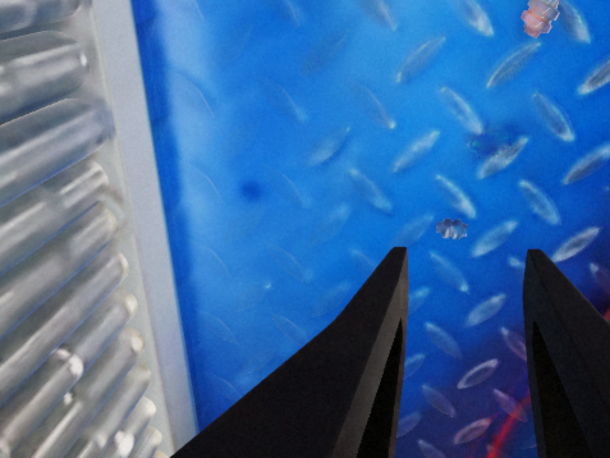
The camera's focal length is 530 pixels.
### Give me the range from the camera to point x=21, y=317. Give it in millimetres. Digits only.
223

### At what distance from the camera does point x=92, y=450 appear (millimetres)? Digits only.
273

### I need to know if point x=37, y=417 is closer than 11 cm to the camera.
No.

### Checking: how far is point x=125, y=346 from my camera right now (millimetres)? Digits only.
290

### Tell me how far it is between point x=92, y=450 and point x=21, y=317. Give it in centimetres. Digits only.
8.1

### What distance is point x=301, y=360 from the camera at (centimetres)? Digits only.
7.6

